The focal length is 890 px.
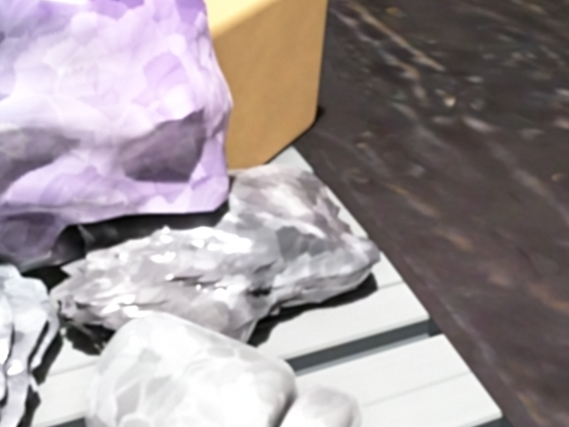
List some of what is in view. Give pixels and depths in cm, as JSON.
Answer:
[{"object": "small bottle", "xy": [181, 421], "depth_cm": 21.1}]

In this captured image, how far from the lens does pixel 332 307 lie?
0.966 ft

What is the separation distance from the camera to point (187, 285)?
0.266 m

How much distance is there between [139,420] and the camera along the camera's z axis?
0.214 metres

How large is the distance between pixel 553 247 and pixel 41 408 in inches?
7.49

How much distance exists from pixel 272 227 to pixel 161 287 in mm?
41

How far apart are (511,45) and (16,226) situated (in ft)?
0.946

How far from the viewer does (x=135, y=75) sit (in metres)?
0.249

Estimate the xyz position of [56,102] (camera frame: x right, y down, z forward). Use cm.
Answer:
(-6.3, -3.0, 24.5)

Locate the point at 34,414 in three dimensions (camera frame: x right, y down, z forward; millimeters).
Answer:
(-70, 57, 250)

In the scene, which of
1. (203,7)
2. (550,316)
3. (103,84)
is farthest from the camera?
(550,316)

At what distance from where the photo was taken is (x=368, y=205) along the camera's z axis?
1.117 feet

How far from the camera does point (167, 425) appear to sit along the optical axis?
0.212m

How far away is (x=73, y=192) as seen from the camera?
0.257 meters

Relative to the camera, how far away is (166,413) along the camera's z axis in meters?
0.212

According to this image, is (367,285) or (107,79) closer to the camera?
(107,79)

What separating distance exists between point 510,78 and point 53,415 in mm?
281

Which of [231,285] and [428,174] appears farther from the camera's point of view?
[428,174]
